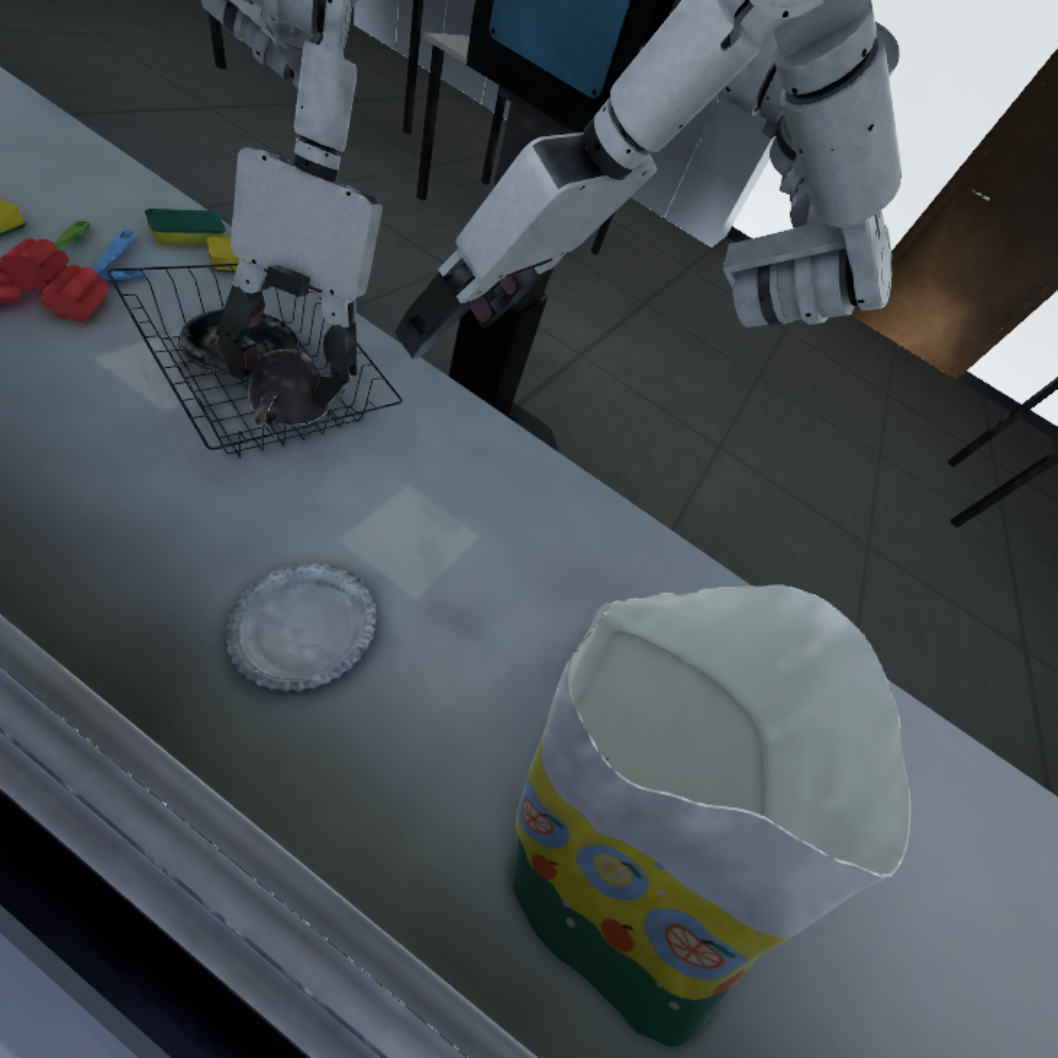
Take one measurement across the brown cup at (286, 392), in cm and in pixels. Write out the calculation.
Physical size ≈ 10.3 cm
Edges: (274, 350), (295, 424)
Apparent size = √((295 - 274)² + (424 - 350)²) = 77 px
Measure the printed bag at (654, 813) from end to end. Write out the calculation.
Physical size ≈ 43.6 cm
Edges: (526, 918), (867, 641)
Apparent size = √((867 - 526)² + (918 - 641)²) = 439 px
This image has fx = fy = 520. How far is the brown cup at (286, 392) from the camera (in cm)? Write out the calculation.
Depth = focal length × physical size / apparent size = 520 × 10.3 / 77 = 69.6 cm
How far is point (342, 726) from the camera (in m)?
0.563
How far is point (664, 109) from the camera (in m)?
0.351
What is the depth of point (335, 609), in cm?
63.0
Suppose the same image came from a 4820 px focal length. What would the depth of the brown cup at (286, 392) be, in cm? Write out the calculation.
Depth = focal length × physical size / apparent size = 4820 × 10.3 / 77 = 644.8 cm
